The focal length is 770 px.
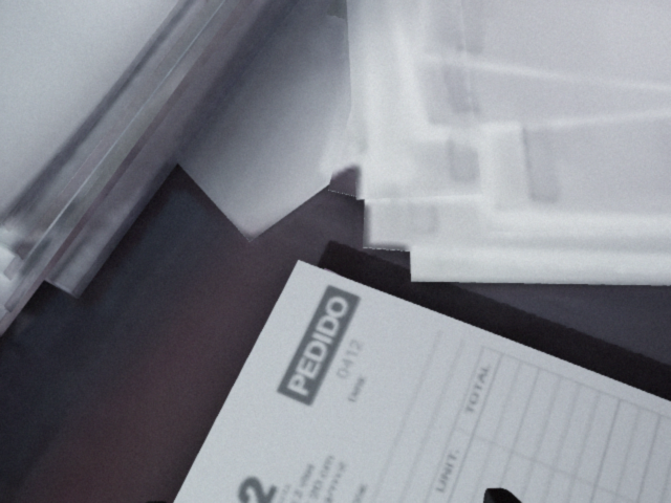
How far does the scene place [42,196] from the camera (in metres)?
0.217

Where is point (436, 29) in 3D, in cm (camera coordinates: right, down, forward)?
(3.5, -7.7, 26.5)

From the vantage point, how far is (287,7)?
0.918ft

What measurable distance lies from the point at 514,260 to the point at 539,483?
0.214ft

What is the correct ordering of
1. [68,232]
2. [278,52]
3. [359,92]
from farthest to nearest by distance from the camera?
[278,52]
[359,92]
[68,232]

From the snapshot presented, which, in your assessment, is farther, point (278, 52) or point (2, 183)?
point (278, 52)

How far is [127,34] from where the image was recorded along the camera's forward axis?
0.233 m

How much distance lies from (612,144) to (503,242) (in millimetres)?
51

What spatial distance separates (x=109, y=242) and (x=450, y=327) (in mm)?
108

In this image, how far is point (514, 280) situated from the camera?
0.747ft

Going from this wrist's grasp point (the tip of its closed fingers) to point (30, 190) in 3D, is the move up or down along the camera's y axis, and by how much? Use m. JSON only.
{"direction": "up", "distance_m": 0.056}

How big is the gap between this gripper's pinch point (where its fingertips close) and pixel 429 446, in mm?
102

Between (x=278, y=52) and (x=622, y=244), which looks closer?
(x=622, y=244)

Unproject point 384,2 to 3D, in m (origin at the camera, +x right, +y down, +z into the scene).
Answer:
(0.017, -0.088, 0.270)

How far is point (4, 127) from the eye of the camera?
0.218 m

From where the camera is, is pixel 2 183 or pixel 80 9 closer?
pixel 2 183

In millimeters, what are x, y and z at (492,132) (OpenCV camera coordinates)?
(51, -38, 247)

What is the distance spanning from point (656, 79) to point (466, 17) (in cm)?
6.7

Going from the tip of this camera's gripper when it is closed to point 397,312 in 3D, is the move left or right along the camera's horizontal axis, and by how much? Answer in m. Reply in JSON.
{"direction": "right", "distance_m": 0.020}

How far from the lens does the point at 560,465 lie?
203mm

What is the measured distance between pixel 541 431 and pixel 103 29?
0.570ft

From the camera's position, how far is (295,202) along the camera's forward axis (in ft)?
0.813

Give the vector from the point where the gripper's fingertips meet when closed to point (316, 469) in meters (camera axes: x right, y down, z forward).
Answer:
(-0.004, 0.019, 0.096)

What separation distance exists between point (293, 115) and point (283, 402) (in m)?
0.101

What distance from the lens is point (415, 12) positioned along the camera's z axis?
0.880 ft

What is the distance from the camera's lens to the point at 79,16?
235 millimetres

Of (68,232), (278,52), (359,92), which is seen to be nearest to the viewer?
(68,232)
